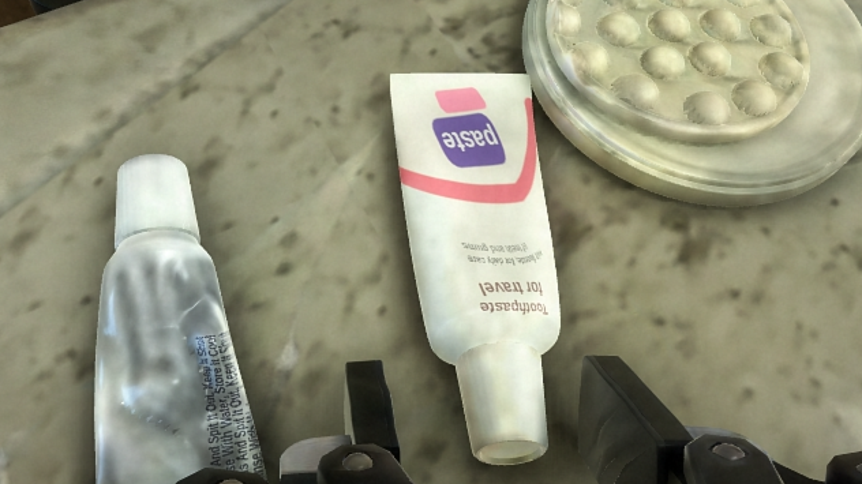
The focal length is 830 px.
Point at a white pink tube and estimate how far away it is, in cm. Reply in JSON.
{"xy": [494, 280], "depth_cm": 17.0}
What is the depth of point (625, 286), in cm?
19.4
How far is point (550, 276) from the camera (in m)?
0.176
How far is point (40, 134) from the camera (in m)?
0.211
